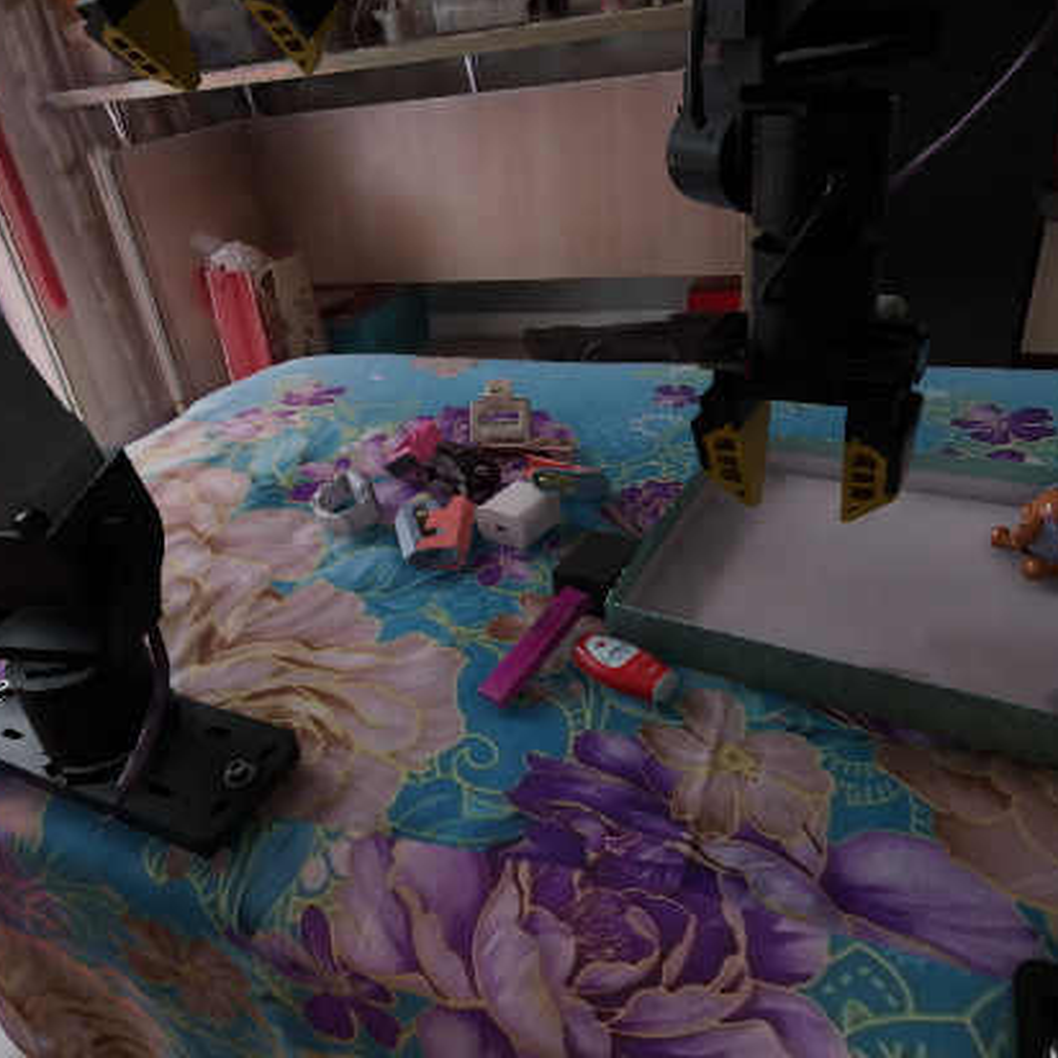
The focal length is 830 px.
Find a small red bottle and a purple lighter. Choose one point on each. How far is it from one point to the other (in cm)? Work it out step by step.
Small red bottle: pixel (612, 656), depth ≈ 43.8 cm
Purple lighter: pixel (537, 645), depth ≈ 44.8 cm
Offset across the image ≈ 3.9 cm
Depth offset = 44.8 - 43.8 = 1.0 cm
Distance = √(offset across the image² + depth offset²) = √(3.9² + 1.0²) = 4.0 cm
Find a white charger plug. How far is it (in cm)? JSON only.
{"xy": [520, 507], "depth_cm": 57.0}
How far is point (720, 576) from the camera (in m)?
0.512
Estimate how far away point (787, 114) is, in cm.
34.2
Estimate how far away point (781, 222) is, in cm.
36.0
